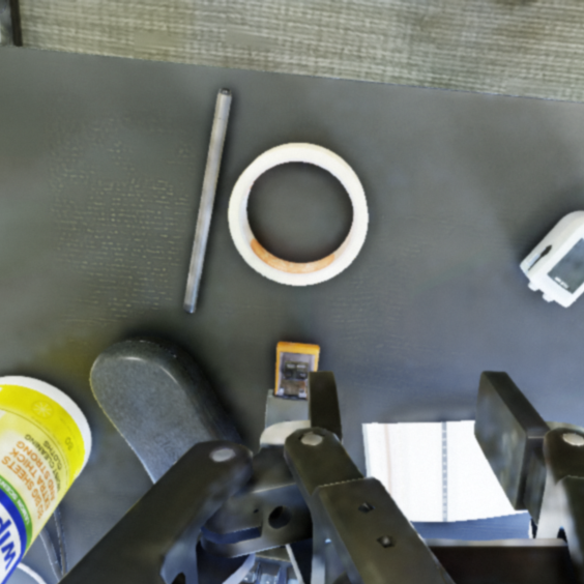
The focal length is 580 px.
Query: I'm curious how wide the pale tape roll at column 275, row 266 is.
(1) 3 centimeters
(2) 9 centimeters
(3) 2 centimeters
(4) 5 centimeters
Result: 2
